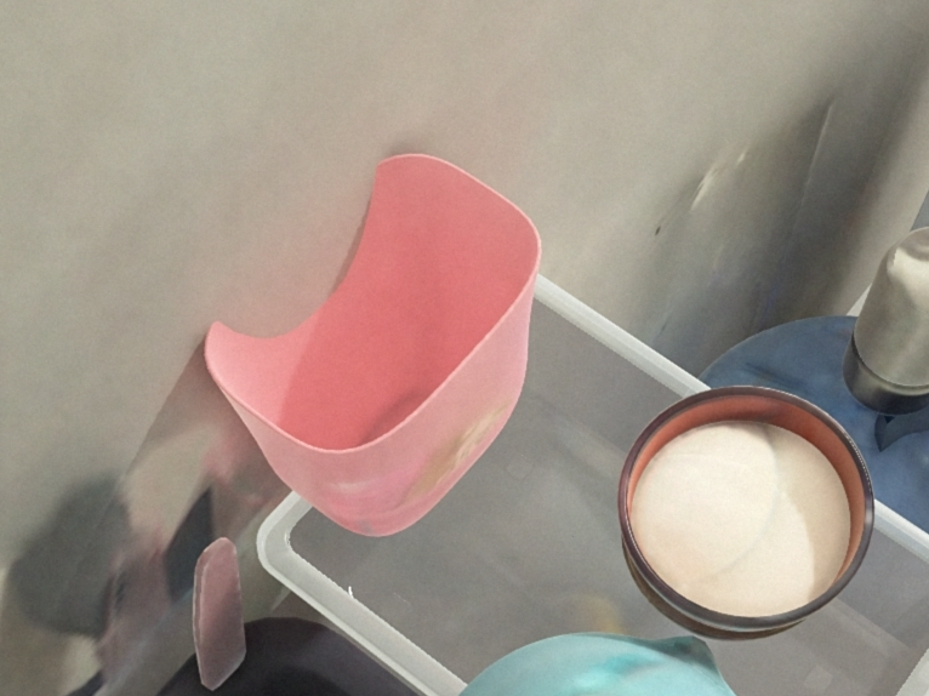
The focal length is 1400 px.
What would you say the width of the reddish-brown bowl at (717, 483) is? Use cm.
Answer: 11.8
